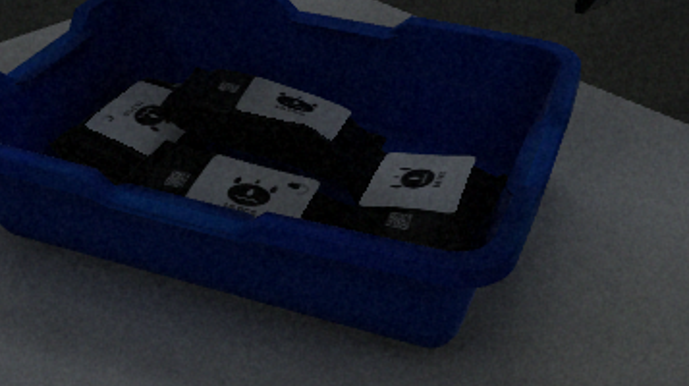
the black package at pixel [253, 120] depth: 51.7 centimeters
length of the black package at pixel [253, 120]: 12.9 centimeters
